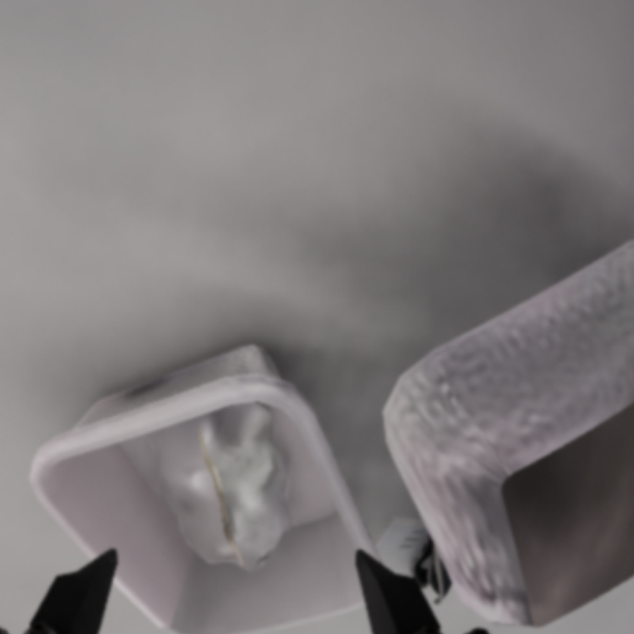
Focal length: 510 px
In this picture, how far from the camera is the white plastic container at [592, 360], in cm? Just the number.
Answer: 18.4
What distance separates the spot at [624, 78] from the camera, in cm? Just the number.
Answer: 28.8
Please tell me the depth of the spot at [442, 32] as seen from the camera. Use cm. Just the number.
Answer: 26.5
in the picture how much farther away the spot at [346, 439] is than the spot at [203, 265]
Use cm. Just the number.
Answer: 7.0
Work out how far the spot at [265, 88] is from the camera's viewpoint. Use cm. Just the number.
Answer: 26.7
